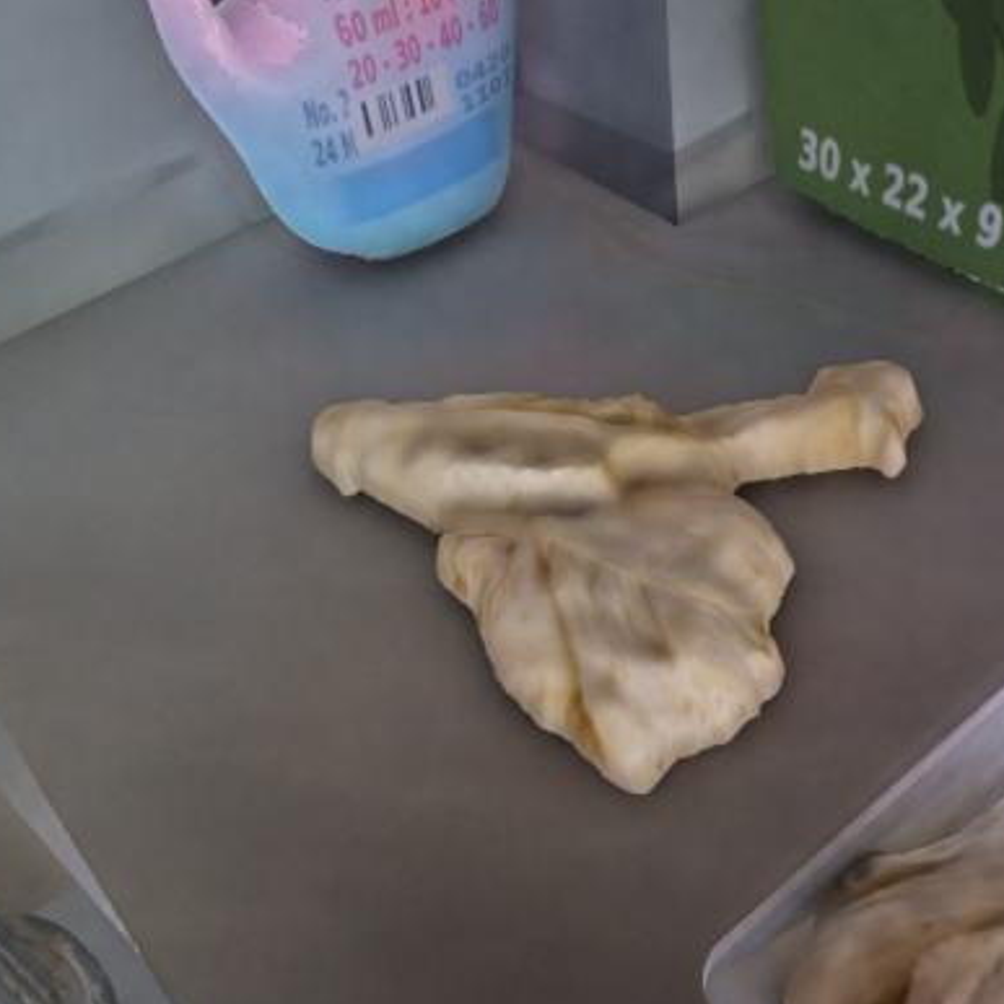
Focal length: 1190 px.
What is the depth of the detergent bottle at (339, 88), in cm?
63.9
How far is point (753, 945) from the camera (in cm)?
41.7
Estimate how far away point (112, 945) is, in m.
1.328
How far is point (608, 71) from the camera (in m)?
0.653
